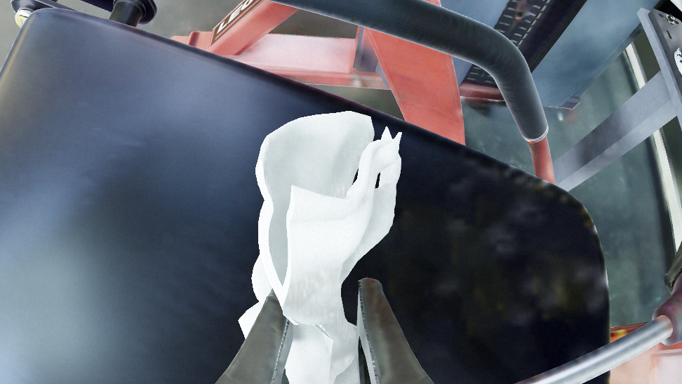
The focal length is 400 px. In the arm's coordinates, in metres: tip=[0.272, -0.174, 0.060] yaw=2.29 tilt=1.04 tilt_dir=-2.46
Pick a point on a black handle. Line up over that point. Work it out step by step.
Black handle: pixel (525, 110)
Where the gripper would land: (313, 310)
Gap right in the image ≈ 0.209 m
Gap up in the image ≈ 0.185 m
Image right, in the arm's axes = (cos(yaw), sin(yaw)) = (cos(2.29), sin(2.29)) = (-0.659, 0.752)
Image up, in the arm's axes = (-sin(yaw), cos(yaw)) = (-0.752, -0.659)
Move = gap right · image right + gap up · image up = 0.209 · (-0.659, 0.752) + 0.185 · (-0.752, -0.659) = (-0.277, 0.035) m
Target = tip + move = (0.272, -0.174) + (-0.277, 0.035) = (-0.005, -0.139) m
Distance to move = √((-0.277)² + 0.035²) = 0.279 m
Lined up already (within 0.02 m)? 0.279 ≥ 0.02, so no
